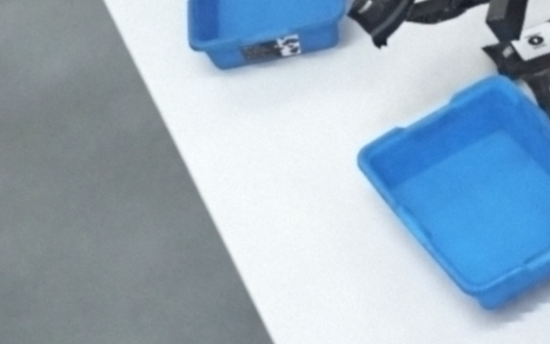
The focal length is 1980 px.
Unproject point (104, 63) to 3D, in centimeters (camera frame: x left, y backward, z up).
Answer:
(36.7, -424.7, 23.5)

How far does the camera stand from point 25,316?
12.446 feet

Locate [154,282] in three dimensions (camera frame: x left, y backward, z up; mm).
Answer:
(229, -3770, -210)

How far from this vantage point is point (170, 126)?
114.80 inches

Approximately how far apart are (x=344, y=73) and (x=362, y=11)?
1.005 feet

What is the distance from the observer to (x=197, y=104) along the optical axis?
293.3 centimetres

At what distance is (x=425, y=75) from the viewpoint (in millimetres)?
2851

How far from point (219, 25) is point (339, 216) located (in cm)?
47.0

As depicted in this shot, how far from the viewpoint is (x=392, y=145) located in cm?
267.9

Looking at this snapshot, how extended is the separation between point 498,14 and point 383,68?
44.6cm

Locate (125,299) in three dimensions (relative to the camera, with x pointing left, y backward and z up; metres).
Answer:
(0.285, -3.757, -0.244)

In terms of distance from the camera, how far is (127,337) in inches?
145.28

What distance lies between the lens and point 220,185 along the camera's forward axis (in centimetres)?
280.4

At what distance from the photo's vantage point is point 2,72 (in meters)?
4.31

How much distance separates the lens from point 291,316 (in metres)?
2.60
